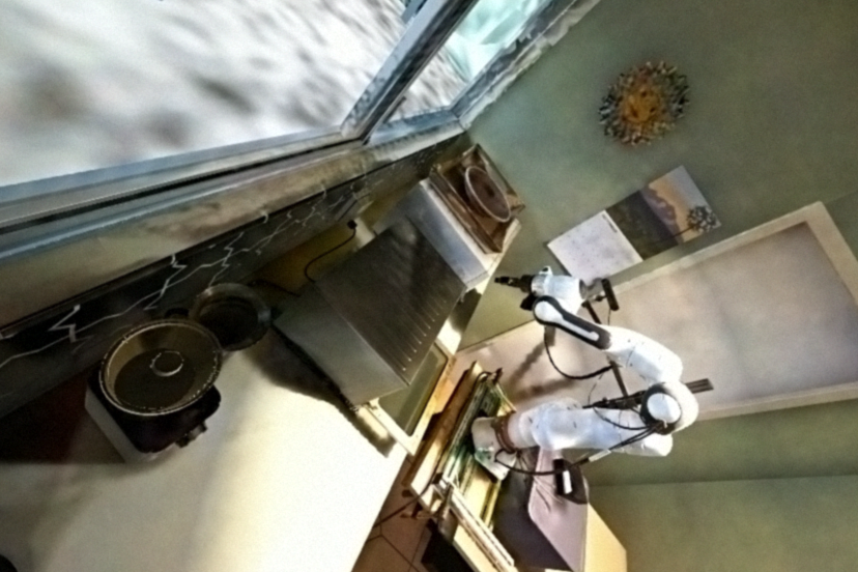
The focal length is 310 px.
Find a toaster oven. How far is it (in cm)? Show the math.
Position in the image: (409, 294)
Edge pixels: (320, 379), (444, 259)
Size in pixels = sqrt((444 - 320)^2 + (379 - 259)^2) = 173 px
True size: about 47.6 cm
Depth = focal length * true size / size in pixels = 310 * 47.6 / 173 = 85.3 cm
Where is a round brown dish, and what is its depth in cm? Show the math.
Position in the image: (482, 189)
Edge pixels: (466, 169), (505, 221)
Size in pixels = sqrt((505 - 466)^2 + (221 - 169)^2) = 65 px
True size: about 24.3 cm
Depth = focal length * true size / size in pixels = 310 * 24.3 / 65 = 115.9 cm
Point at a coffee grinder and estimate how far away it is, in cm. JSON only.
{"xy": [145, 406], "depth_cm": 38.8}
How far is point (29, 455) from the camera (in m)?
0.467
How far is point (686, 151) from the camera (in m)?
1.211
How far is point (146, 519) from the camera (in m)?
0.513
